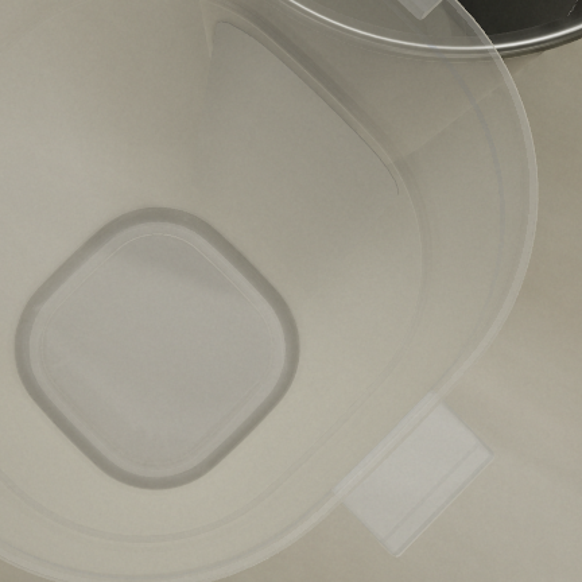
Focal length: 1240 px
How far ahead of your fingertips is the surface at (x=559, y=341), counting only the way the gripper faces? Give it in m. 0.137
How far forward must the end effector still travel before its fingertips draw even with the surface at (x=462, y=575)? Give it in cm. 10.4
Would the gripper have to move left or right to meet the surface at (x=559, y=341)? right
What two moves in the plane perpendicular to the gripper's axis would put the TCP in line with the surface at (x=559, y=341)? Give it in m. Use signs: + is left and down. [-0.098, 0.087]
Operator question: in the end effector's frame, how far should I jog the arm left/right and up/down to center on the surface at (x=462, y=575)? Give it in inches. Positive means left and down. [-2.9, 5.1]
